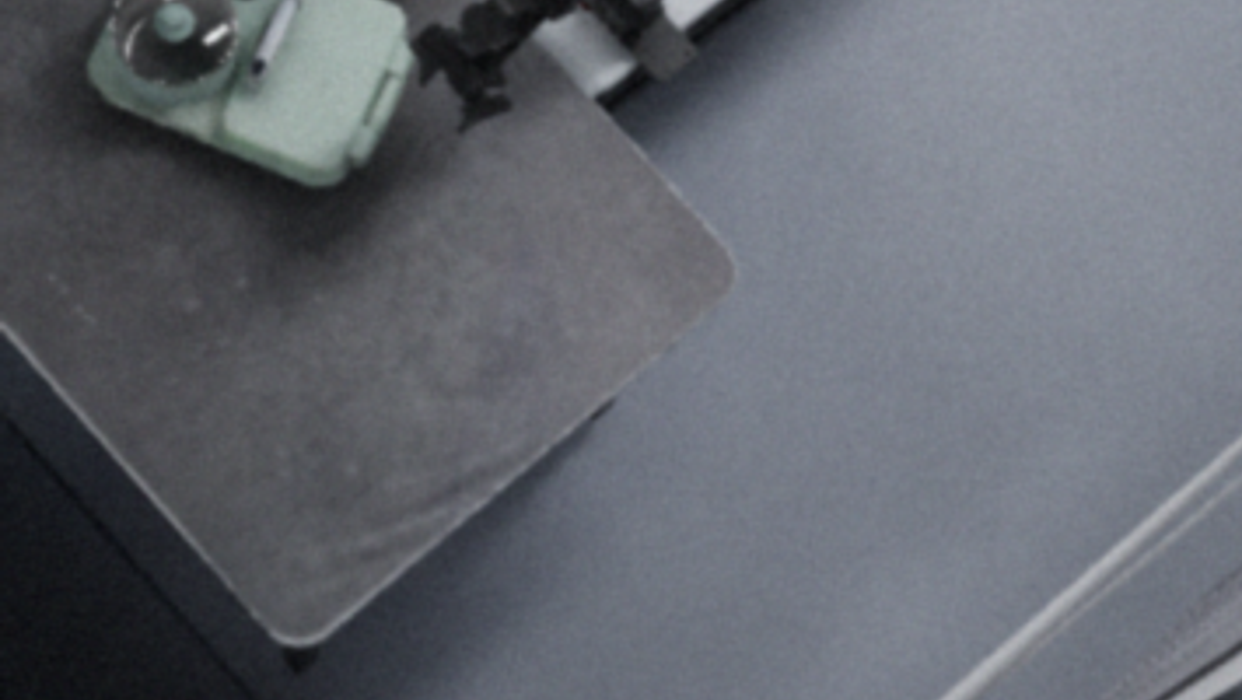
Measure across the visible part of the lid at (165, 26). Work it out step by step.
True size ≈ 15.5 cm
Opposite edges: (111, 26), (237, 26)
Apparent size = 237 - 111 = 126 px
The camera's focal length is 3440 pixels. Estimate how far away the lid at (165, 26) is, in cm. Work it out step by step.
Distance = focal length * true size / apparent size = 3440 * 15.5 / 126 = 423.2 cm
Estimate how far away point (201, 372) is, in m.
4.359
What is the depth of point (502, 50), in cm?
415.3
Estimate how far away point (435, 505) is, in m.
4.360
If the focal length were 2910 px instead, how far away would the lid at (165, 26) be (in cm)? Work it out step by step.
Distance = focal length * true size / apparent size = 2910 * 15.5 / 126 = 358.0 cm
